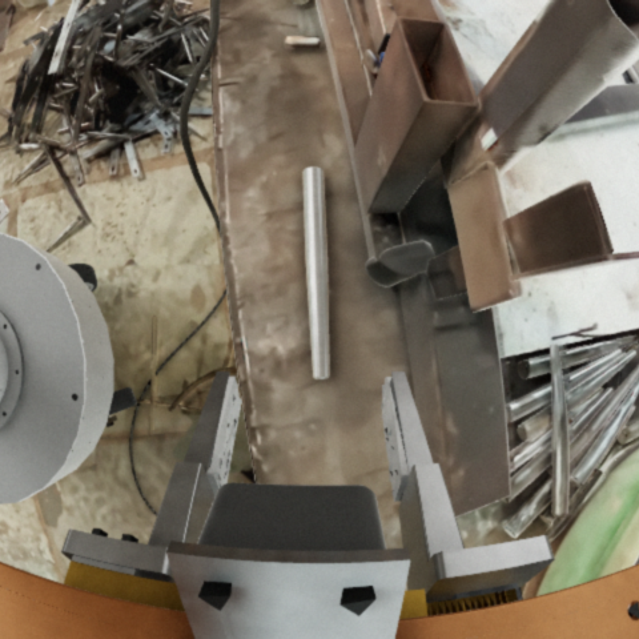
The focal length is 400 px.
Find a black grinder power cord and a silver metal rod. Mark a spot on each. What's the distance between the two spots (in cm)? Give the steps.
Black grinder power cord: at (209, 49), depth ≈ 27.9 cm
Silver metal rod: at (314, 225), depth ≈ 27.1 cm
Gap across the image ≈ 18.7 cm
Depth gap = 27.9 − 27.1 = 0.8 cm
Distance = √(gap across the image² + depth gap²) = √(18.7² + 0.8²) = 18.7 cm
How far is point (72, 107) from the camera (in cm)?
93.2
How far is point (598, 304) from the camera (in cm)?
30.2
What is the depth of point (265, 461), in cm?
26.8
